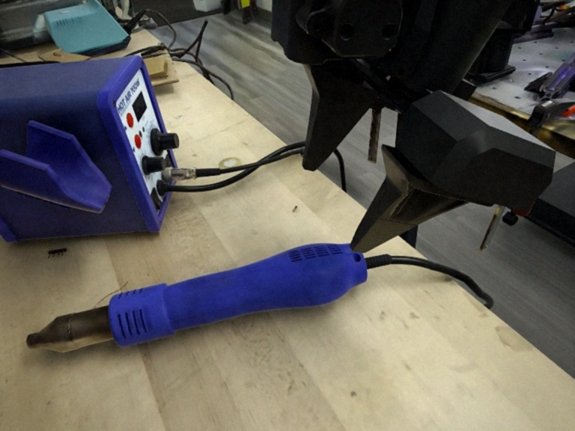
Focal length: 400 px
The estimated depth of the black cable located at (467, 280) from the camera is 32 centimetres.
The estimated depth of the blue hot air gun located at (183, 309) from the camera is 28 centimetres.
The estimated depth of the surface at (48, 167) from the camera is 27 centimetres.
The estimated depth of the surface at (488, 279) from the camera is 147 centimetres.
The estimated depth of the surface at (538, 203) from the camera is 154 centimetres.
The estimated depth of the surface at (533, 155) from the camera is 16 centimetres.
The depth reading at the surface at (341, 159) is 55 centimetres.
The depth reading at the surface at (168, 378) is 27 centimetres.
